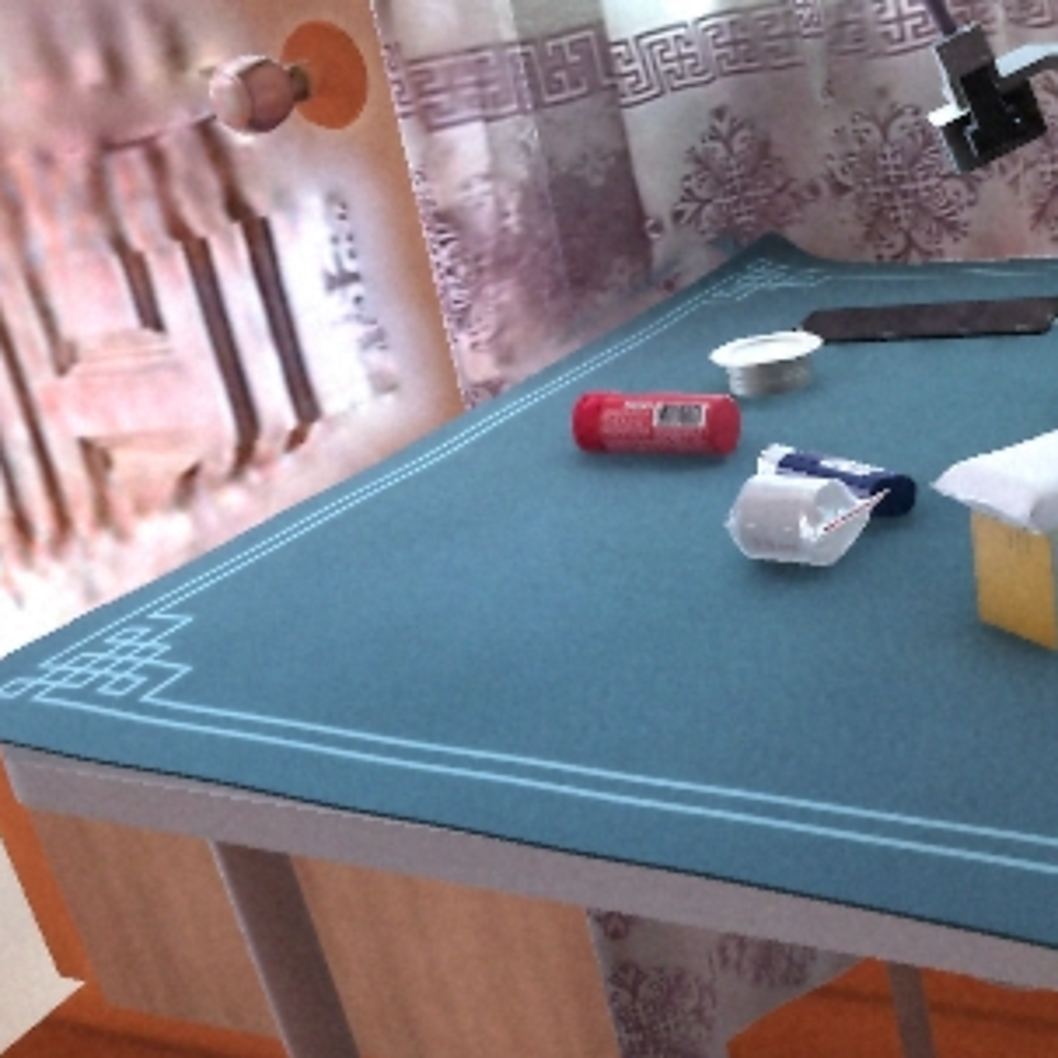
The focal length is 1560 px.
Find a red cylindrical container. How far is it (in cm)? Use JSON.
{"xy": [672, 417], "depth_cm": 84.0}
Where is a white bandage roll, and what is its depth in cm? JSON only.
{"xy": [818, 511], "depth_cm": 65.8}
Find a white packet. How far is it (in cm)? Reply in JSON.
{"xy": [1056, 487], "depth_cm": 55.0}
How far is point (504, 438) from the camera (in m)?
0.933
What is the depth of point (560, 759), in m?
0.553
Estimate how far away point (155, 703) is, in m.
0.657
